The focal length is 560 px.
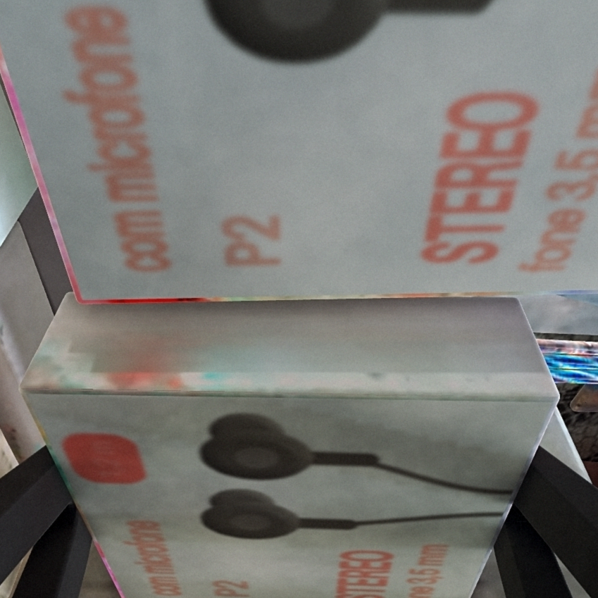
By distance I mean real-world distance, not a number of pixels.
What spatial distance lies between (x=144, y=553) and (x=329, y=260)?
7.4cm

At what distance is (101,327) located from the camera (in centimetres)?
8.7

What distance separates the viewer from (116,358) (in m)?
0.082

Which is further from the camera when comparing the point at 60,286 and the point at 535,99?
the point at 60,286

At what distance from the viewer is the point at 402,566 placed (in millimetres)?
112

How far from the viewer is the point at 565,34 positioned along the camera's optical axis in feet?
0.182

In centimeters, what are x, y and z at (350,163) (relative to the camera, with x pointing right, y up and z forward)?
(0.6, 1.6, 6.4)

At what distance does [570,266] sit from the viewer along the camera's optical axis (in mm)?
76

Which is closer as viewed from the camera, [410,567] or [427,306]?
[427,306]

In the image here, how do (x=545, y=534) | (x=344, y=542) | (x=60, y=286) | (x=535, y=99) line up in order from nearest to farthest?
(x=535, y=99), (x=545, y=534), (x=344, y=542), (x=60, y=286)

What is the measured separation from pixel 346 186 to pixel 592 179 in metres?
0.029

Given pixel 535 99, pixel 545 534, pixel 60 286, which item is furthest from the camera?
pixel 60 286

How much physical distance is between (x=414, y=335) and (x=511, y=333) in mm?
15

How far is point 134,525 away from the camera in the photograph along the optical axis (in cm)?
10.3

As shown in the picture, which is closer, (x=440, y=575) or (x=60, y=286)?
(x=440, y=575)

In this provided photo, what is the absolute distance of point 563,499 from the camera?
0.080 m

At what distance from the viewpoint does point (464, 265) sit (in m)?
0.075

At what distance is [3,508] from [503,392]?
0.070 meters

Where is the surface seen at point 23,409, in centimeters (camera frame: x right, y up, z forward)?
(-6.6, -2.6, 13.4)

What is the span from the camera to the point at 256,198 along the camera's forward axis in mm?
67

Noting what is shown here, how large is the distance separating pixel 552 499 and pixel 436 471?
0.017 m

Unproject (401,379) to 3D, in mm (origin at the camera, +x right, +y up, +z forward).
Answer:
(14, -11, 79)
